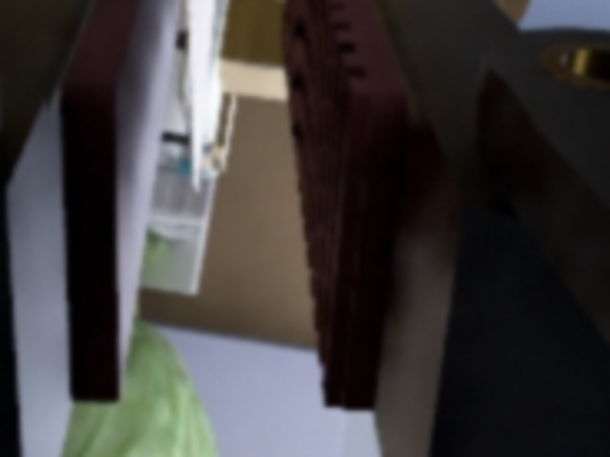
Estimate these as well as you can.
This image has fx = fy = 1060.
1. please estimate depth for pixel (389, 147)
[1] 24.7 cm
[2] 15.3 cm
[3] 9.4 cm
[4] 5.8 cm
4
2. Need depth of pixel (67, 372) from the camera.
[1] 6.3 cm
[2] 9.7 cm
1
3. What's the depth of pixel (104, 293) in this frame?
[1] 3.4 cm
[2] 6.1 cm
2
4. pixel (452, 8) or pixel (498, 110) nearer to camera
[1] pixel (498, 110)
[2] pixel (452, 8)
1
